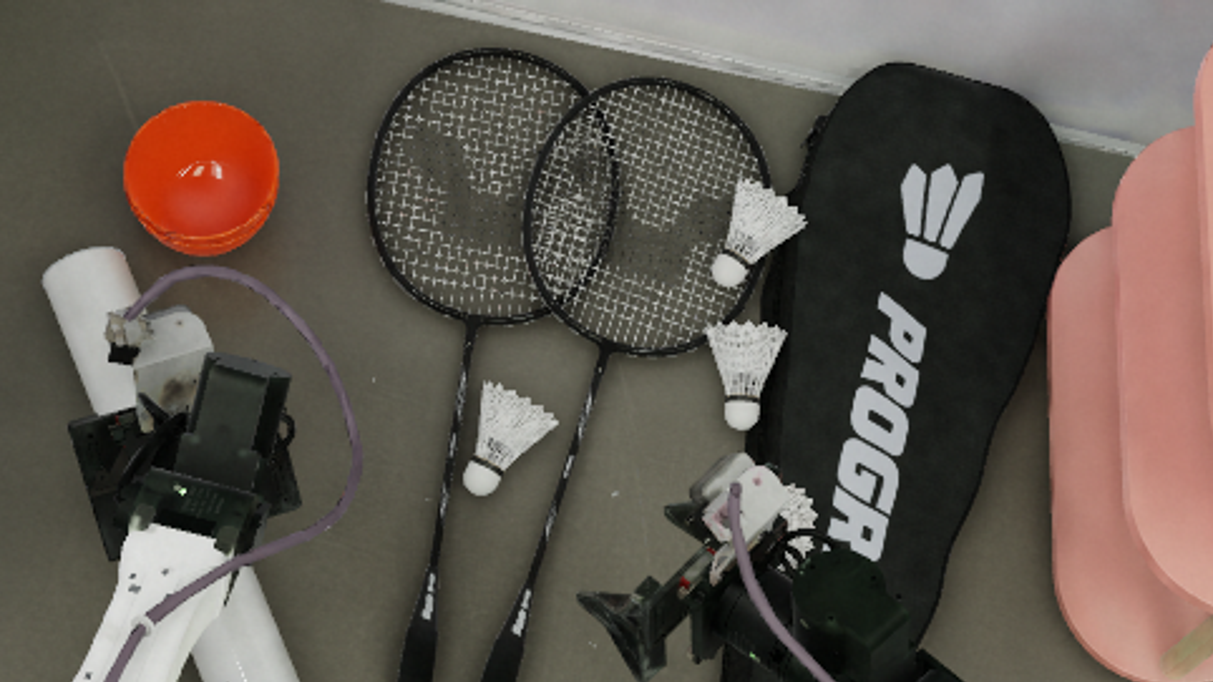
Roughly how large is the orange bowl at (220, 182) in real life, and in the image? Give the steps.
Real size: about 12.0 cm
Opposite edges: (148, 118), (253, 223)
Apparent size = sqrt((253 - 148)^2 + (223 - 118)^2) = 148 px
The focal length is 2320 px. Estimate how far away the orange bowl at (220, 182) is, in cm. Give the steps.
Depth = focal length * real size / apparent size = 2320 * 12.0 / 148 = 188.1 cm
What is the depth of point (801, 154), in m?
1.95
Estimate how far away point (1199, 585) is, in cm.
167.8
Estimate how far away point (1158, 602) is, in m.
1.85
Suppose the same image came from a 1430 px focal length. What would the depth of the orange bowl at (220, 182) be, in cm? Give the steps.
Depth = focal length * real size / apparent size = 1430 * 12.0 / 148 = 115.9 cm
